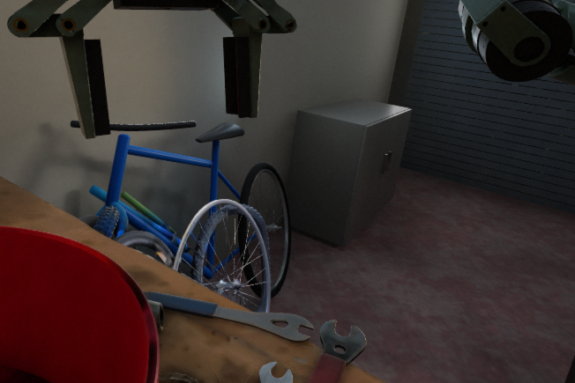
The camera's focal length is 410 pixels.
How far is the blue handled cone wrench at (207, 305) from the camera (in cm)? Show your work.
Physical size ~ 16.7 cm
Opposite edges: (150, 291), (298, 329)
Size in the image = sqrt((298 - 150)**2 + (329 - 291)**2) = 153 px
Depth = focal length * physical size / size in the image = 410 * 16.7 / 153 = 44.8 cm
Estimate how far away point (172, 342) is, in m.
0.40
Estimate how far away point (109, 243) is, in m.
0.55
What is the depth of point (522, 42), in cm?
44.1
